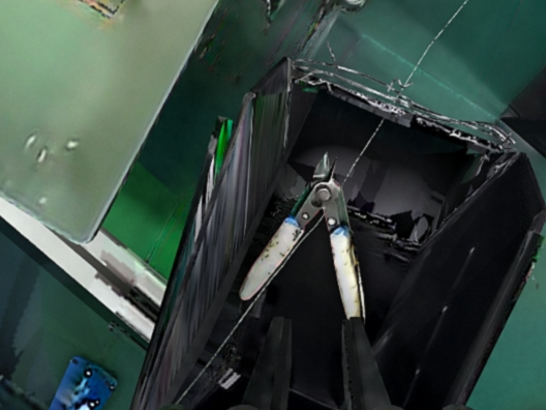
Q: Let me know the depth of the white handled cutter at <325, 188>. Answer in millimetres. Number only.
A: 249
Q: How far apart are the white handled cutter at <325, 188> and point <121, 4> in real space, point to point (millimetres)? Number only.
A: 127
Q: What's the camera's distance to point <255, 386> (millimetres)? Number only.
A: 155
Q: I want to know how far point <232, 358> is from point <516, 200>. Answer in millimetres. Number only.
A: 210
Q: what is distance of point <232, 358> to the camera
Answer in millimetres. Number only.
A: 321
